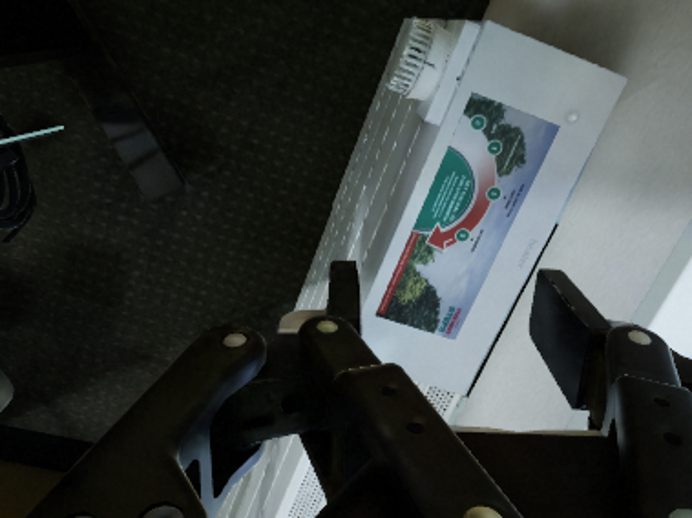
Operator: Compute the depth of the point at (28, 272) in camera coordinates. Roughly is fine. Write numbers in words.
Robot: One hundred twelve centimetres.
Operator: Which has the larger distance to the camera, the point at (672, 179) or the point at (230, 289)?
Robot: The point at (230, 289).
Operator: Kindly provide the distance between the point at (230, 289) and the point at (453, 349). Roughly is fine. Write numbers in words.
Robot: Seventy-one centimetres.
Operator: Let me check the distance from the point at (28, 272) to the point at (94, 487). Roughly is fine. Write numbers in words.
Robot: One hundred nineteen centimetres.
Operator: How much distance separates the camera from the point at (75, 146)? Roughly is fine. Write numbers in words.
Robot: One hundred three centimetres.
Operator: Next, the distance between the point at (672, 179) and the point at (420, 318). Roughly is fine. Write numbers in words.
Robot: Twenty-two centimetres.
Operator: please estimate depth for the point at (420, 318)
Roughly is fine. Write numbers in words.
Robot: Fifty centimetres.
